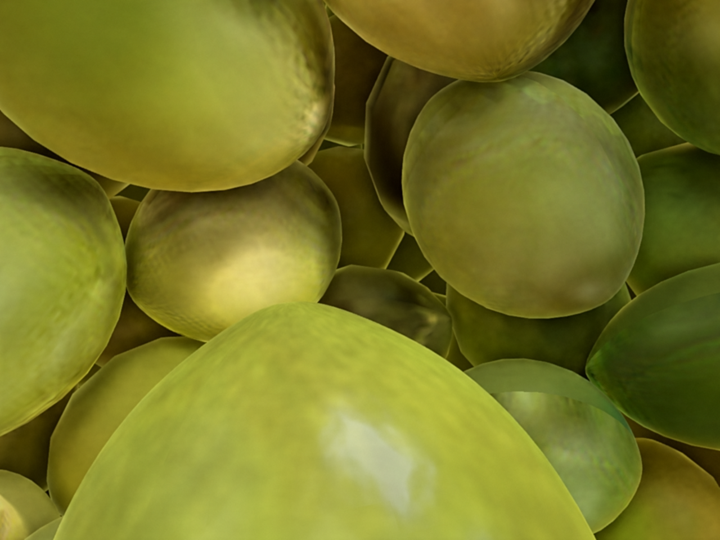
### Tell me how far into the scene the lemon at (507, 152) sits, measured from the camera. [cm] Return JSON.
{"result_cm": 14.5}

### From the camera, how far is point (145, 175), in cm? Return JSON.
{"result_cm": 14.1}

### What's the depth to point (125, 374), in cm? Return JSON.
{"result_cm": 17.6}

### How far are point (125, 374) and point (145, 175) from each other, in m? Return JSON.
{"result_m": 0.058}

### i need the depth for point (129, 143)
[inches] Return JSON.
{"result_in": 5.2}

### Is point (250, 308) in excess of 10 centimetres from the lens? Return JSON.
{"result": true}

